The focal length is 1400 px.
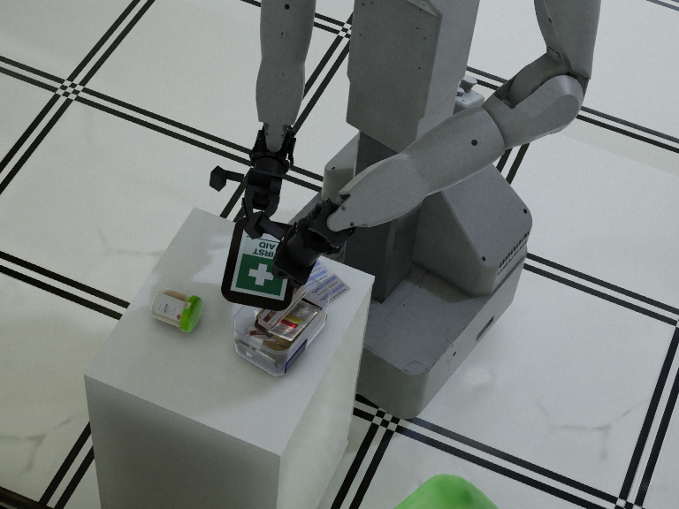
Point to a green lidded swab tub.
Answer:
(170, 302)

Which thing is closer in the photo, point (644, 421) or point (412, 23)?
point (412, 23)

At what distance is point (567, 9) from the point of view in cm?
226.2

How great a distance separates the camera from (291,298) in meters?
2.564

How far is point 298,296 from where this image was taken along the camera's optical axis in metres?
2.615

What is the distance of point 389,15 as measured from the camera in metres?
2.539

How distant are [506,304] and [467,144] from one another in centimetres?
114.9

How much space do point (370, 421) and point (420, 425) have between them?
11.8 cm

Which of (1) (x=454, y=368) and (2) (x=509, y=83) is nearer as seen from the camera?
(2) (x=509, y=83)

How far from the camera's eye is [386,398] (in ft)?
10.497

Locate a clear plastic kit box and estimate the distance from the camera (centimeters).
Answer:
(243, 319), 259.9 centimeters

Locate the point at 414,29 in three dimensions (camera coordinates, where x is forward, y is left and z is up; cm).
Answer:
(252.2, -13.5, 40.7)

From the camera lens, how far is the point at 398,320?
3.170 m

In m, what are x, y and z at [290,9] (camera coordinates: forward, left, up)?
(2.651, 0.093, 0.466)

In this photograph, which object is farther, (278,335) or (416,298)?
(416,298)

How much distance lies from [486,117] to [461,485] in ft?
3.084

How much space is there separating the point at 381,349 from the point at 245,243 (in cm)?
62.2

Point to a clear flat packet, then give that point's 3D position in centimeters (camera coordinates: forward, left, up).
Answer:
(300, 310), at (261.6, 7.4, -10.5)

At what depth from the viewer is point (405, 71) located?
8.560ft

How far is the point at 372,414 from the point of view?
330.9 centimetres
